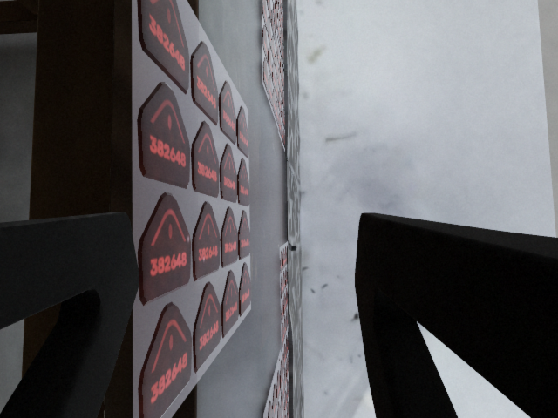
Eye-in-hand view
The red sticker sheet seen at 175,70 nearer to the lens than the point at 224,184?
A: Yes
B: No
A
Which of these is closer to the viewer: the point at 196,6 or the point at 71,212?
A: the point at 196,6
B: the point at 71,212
A
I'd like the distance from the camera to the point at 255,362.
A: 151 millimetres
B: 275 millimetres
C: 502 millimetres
B
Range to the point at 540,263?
22 millimetres.
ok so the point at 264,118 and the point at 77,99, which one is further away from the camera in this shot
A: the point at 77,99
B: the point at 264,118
B
